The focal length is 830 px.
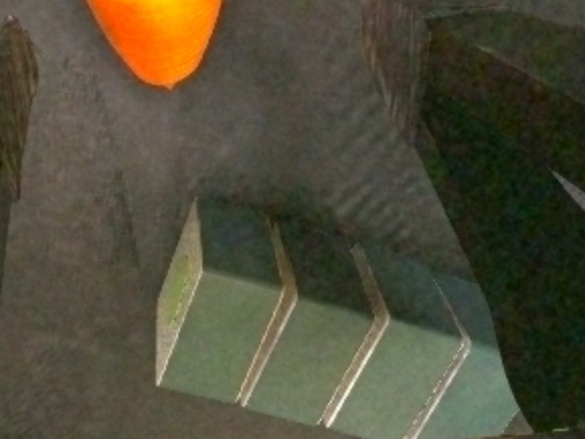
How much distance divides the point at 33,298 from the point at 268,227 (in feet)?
0.23

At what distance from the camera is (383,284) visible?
0.22 meters

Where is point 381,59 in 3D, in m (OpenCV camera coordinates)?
(0.014, -0.026, 0.136)

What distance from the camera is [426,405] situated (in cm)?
22.1

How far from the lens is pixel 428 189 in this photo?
23.0cm

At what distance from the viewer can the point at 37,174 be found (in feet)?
0.69

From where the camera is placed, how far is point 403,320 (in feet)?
0.68

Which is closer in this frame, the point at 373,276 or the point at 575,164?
the point at 575,164

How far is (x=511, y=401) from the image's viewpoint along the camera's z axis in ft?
0.72

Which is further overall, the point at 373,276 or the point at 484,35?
the point at 373,276

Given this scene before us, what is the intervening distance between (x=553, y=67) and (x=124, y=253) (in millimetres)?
152

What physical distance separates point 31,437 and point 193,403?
5.2cm

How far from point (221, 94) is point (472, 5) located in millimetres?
96

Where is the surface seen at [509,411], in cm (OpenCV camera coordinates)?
(5.3, 4.7, 22.2)

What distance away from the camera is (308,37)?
204 millimetres

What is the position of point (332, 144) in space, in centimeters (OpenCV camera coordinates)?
(1.0, -2.0, 21.9)

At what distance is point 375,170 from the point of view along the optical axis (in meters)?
0.23

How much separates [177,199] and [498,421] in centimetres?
9.8

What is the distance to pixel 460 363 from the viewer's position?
0.21m

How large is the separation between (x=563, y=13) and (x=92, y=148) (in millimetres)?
120
